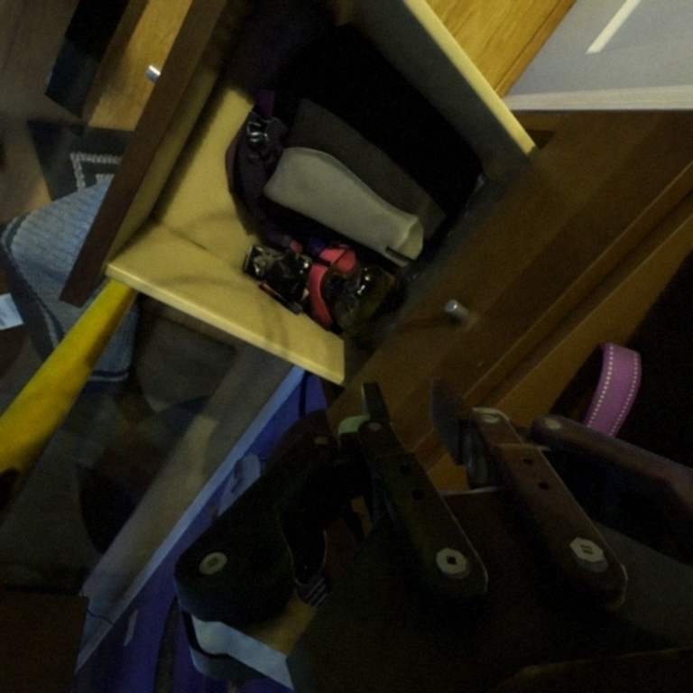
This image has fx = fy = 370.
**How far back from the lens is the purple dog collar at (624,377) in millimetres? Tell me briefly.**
Looks like 238 mm.

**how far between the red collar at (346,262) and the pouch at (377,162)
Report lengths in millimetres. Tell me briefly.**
Straight line: 112 mm.

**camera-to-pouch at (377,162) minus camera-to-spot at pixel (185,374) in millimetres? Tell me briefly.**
My estimate is -1032 mm.

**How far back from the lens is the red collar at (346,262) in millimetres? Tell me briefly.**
442 mm.

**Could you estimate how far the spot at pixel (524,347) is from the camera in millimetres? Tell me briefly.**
Approximately 250 mm.

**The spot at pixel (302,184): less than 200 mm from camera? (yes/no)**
no

